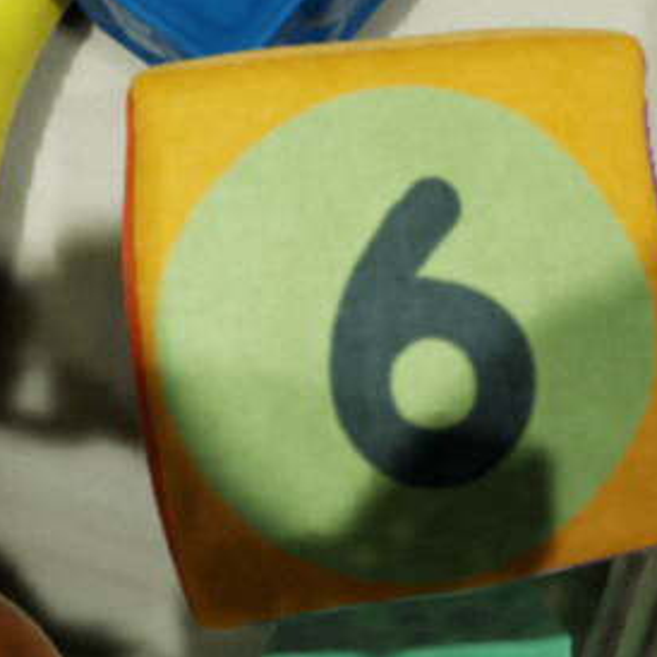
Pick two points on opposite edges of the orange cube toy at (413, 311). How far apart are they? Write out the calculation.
Physical size ~ 7.6 cm
Edge pixels: (371, 38), (457, 594)
Size in pixels = sqrt((457 - 371)**2 + (594 - 38)**2) = 563 px
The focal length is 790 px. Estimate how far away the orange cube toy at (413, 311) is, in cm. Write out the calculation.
Distance = focal length * physical size / size in pixels = 790 * 7.6 / 563 = 10.7 cm
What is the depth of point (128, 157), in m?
0.11
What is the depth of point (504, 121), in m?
0.11
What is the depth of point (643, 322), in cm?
10.5
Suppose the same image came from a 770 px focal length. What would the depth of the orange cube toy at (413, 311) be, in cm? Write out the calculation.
Distance = focal length * physical size / size in pixels = 770 * 7.6 / 563 = 10.4 cm
